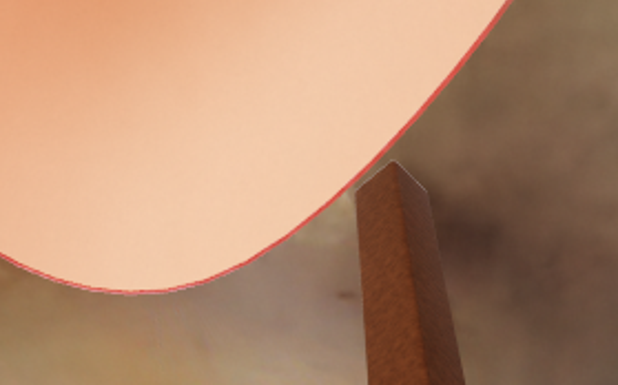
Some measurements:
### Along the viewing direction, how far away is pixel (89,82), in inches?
11.6 inches

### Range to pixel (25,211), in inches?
9.7 inches

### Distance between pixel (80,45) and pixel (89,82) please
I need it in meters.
0.020 meters

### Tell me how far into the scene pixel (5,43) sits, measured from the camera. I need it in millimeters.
286 millimeters

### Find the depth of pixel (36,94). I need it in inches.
11.0 inches

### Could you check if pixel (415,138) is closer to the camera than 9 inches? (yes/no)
no

